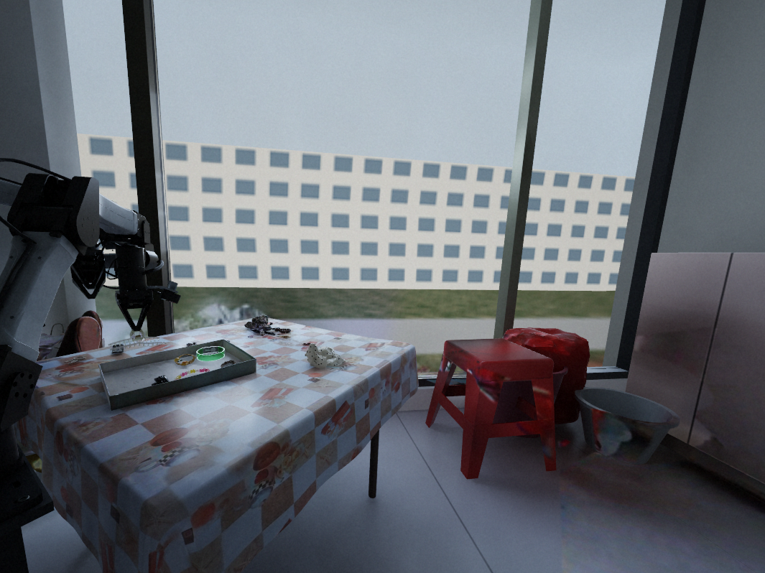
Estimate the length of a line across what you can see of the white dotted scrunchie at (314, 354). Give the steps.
Real size: about 10.9 cm
Edges: (305, 353), (344, 362)
Size in the image = sqrt((344 - 305)^2 + (362 - 353)^2) = 40 px
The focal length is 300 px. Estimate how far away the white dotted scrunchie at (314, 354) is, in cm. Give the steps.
Distance from the camera = focal length * real size / size in the image = 300 * 10.9 / 40 = 81.8 cm
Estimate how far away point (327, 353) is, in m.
0.848
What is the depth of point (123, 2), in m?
1.217
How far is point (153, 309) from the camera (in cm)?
141.9
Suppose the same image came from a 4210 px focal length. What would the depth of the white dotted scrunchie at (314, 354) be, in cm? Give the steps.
Distance from the camera = focal length * real size / size in the image = 4210 * 10.9 / 40 = 1147.2 cm
